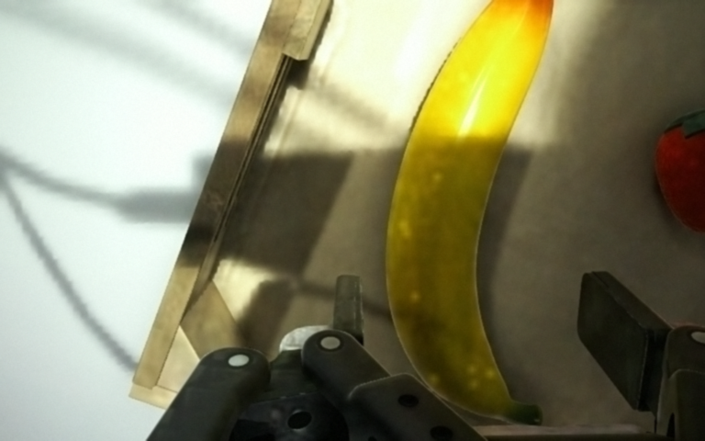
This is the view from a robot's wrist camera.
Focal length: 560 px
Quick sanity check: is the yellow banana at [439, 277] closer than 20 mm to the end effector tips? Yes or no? no
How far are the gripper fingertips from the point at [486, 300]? 89 mm
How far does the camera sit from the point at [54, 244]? 247 mm
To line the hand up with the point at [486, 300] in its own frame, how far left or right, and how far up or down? 27 mm right and 39 mm down
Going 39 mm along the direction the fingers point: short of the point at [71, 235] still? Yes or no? yes
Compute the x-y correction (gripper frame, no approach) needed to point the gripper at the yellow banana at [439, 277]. 2 mm left and 11 mm down
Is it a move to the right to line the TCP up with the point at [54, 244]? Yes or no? no
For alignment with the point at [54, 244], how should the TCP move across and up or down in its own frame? 166 mm left and 13 mm down
